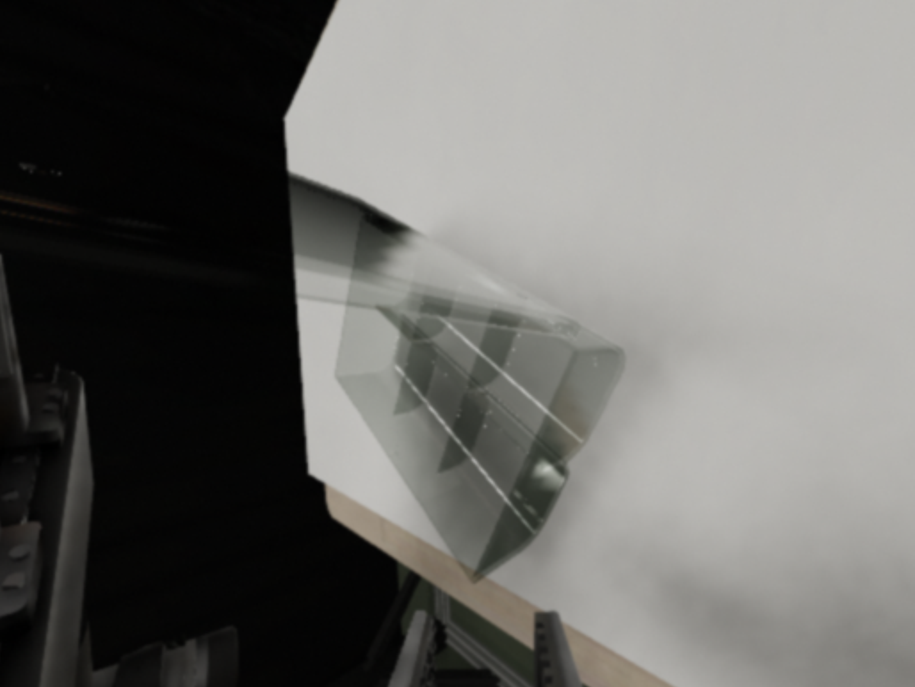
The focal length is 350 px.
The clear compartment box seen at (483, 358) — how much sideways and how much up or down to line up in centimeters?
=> left 0.3 centimeters, up 8.3 centimeters
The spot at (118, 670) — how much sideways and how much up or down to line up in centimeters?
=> left 22.6 centimeters, down 10.9 centimeters
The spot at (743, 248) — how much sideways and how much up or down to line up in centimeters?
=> right 8.6 centimeters, up 12.4 centimeters
